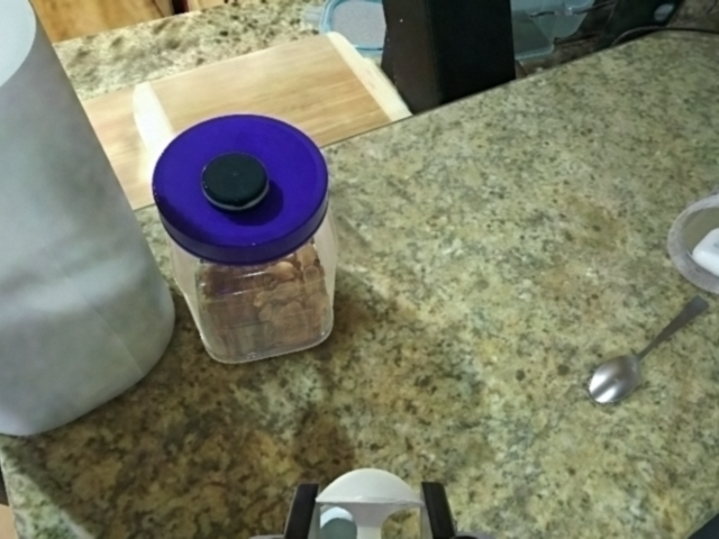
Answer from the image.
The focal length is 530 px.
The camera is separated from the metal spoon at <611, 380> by 46.1 cm.
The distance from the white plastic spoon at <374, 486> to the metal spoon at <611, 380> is 38.6 cm.
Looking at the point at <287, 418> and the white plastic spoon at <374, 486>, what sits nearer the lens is the white plastic spoon at <374, 486>.
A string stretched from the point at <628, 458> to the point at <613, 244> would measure 22.5 cm.
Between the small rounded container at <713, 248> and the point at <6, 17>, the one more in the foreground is the point at <6, 17>.
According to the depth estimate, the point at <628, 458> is 43.8 cm from the camera.
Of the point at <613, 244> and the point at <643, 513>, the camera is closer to the point at <643, 513>.
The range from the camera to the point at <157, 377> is 44.6 cm.
